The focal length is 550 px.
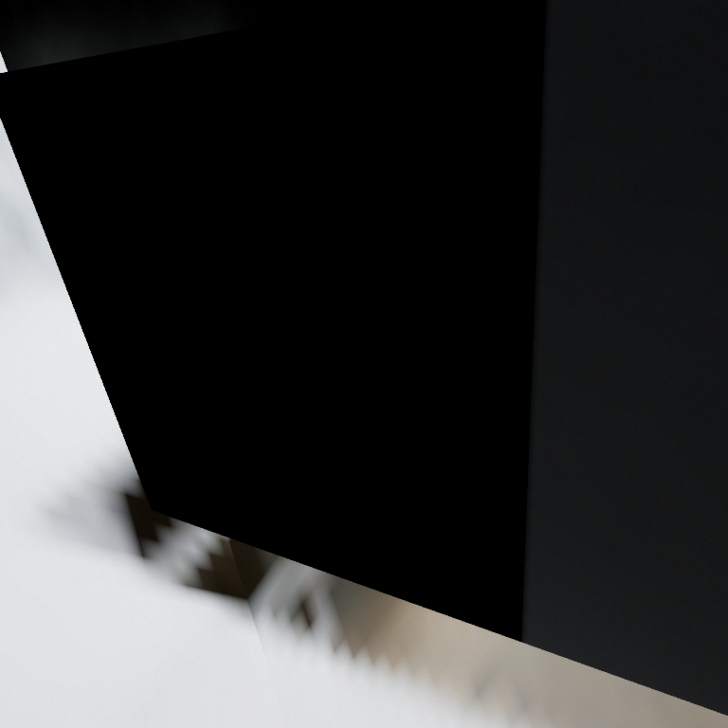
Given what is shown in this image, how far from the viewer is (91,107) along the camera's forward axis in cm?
193.9

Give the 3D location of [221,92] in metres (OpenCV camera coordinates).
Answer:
(-0.432, -0.823, 1.669)

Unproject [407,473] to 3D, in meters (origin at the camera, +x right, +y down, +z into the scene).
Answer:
(0.162, 0.410, 2.063)

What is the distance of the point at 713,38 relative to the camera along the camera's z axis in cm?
109.5

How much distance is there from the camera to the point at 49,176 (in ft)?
7.266

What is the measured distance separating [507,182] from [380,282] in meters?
0.494

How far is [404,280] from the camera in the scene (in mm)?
1680

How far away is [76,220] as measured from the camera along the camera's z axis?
226.5 cm

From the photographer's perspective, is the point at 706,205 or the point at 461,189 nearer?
the point at 706,205

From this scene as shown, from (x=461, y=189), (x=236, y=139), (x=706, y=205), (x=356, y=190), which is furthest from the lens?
(x=236, y=139)

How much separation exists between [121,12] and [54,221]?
0.915m

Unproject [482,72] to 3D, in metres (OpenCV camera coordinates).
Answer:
(0.282, -0.696, 1.315)

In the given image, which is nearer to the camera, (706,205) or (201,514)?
(706,205)

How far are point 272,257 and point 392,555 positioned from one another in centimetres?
133.4

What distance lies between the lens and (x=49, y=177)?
87.30 inches

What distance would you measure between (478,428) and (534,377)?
0.926ft

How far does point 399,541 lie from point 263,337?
39.44 inches

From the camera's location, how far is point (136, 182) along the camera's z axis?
6.583ft

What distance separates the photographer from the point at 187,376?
2.413 m

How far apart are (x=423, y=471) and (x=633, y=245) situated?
3.478ft

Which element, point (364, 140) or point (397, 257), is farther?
point (397, 257)

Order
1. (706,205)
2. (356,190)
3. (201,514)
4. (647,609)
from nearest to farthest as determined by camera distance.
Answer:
(706,205) → (356,190) → (647,609) → (201,514)

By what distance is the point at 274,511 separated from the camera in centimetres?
258.8
